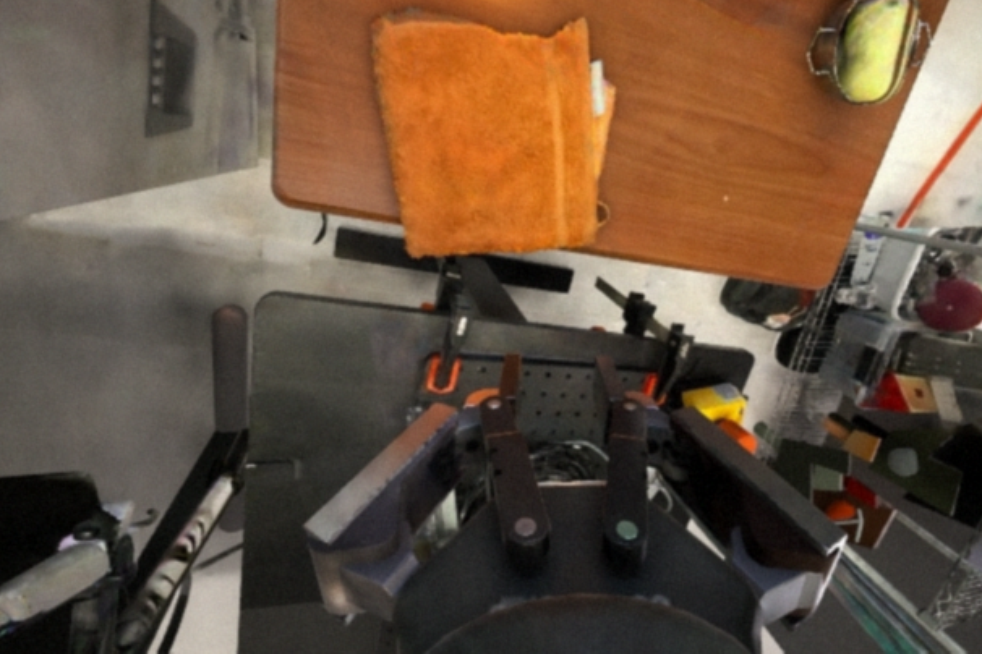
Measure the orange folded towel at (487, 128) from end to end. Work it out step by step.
Actual span ≈ 18.9 cm
Edges: (384, 134), (609, 123)
Apparent span = √((609 − 384)² + (134 − 123)²) = 225 px
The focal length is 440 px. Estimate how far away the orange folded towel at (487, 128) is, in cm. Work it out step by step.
Distance from the camera = focal length × actual span ÷ apparent span = 440 × 18.9 ÷ 225 = 37.0 cm
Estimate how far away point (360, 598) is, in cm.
10.9
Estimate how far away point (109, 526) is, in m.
0.248
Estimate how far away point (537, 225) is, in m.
0.398
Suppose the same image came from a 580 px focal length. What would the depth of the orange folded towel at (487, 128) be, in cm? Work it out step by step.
Distance from the camera = focal length × actual span ÷ apparent span = 580 × 18.9 ÷ 225 = 48.7 cm
